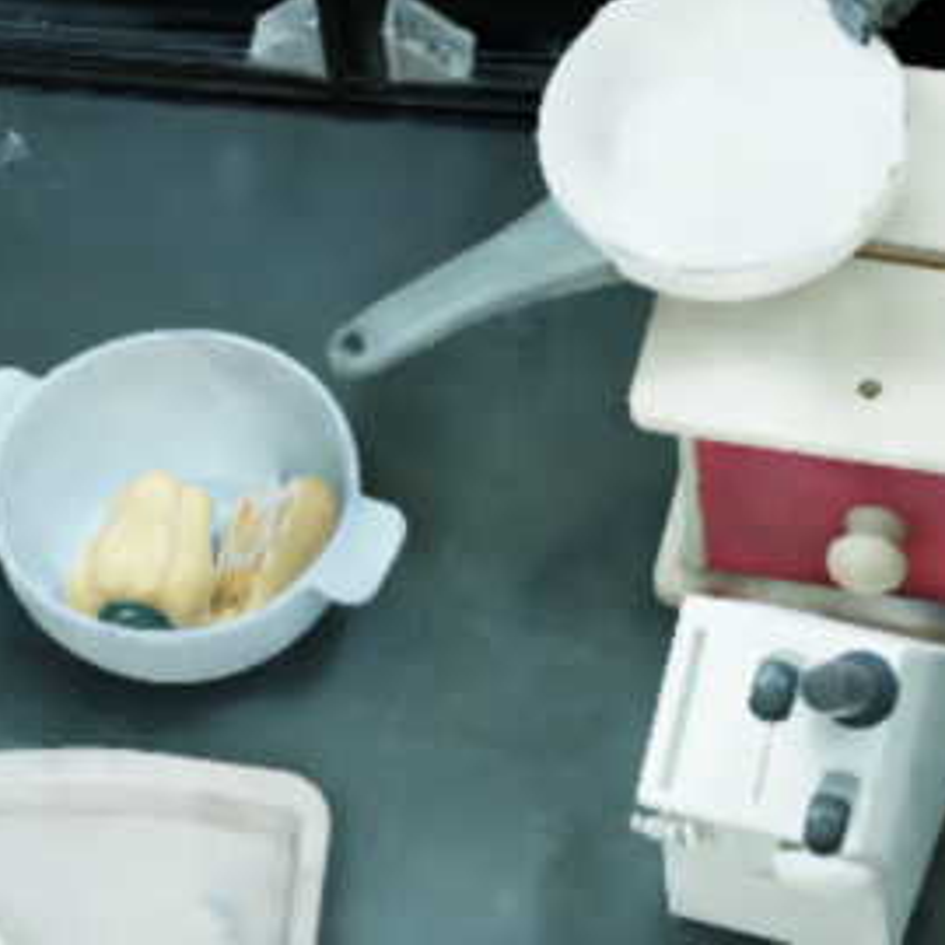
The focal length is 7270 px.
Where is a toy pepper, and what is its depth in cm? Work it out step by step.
Position in the image: (148, 540)
Opposite edges: (81, 551), (213, 551)
Span in pixels = 213 − 81 = 132 px
True span ≈ 4.3 cm
Distance from the camera = focal length × true span / span in pixels = 7270 × 4.3 / 132 = 236.8 cm
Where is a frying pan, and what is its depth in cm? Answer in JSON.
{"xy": [673, 166], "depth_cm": 228.7}
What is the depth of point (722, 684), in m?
2.186
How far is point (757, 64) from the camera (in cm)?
230.6
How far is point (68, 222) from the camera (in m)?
2.453
